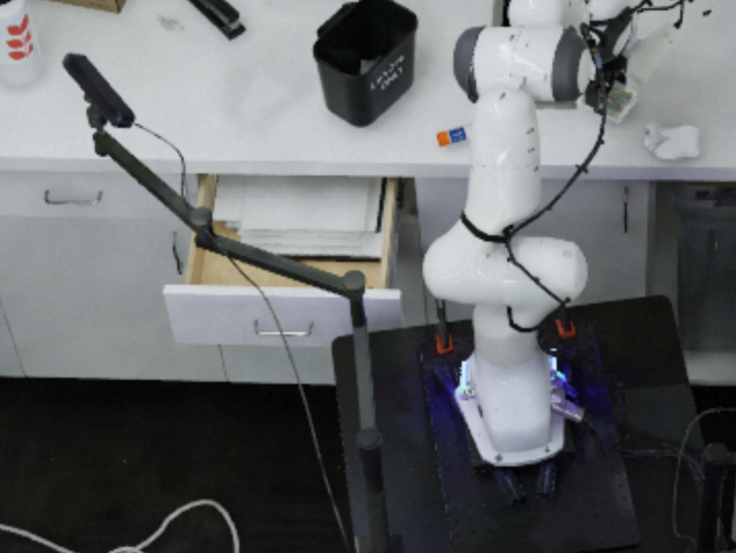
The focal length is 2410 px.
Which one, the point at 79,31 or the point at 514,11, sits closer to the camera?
the point at 514,11

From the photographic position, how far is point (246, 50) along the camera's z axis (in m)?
4.539

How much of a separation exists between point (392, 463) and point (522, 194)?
605 millimetres

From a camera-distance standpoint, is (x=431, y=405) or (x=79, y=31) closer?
(x=431, y=405)

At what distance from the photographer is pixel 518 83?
12.077 ft

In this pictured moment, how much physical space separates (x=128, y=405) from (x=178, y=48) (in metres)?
0.918

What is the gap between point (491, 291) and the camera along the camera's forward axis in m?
3.756

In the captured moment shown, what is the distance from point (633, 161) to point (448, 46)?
17.39 inches

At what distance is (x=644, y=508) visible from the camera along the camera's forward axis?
397.2 centimetres

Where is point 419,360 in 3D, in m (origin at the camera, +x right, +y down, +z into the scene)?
(0.089, 0.145, 4.181)

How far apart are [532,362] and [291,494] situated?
1160 millimetres

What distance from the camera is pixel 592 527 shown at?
3.943m

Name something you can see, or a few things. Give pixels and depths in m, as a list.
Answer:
- white water bottle (15, 42): 4.421 m
- black landfill bin (363, 31): 4.426 m

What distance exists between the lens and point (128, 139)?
14.534 feet

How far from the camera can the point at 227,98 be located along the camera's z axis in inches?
176.07

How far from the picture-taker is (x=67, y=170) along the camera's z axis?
444.3 centimetres

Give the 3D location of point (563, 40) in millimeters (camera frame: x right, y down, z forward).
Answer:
(299, -360, 3681)

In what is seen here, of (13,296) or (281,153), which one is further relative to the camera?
(13,296)
